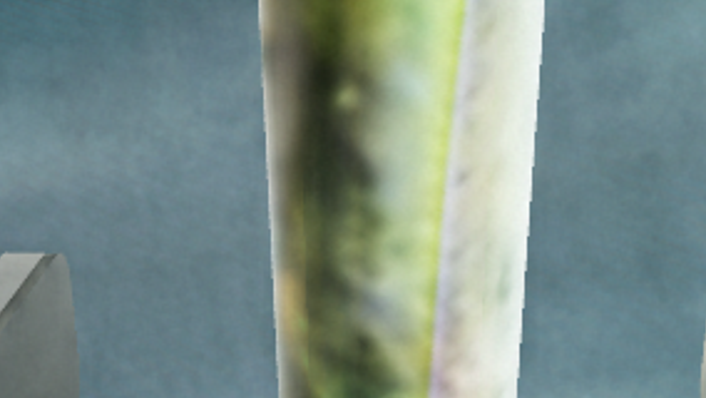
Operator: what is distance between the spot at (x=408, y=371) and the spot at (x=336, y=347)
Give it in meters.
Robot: 0.011 metres
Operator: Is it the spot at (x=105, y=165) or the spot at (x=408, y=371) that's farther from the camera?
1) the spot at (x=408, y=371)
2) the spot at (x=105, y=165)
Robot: 2)
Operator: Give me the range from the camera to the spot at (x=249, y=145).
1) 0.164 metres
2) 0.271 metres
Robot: 2)
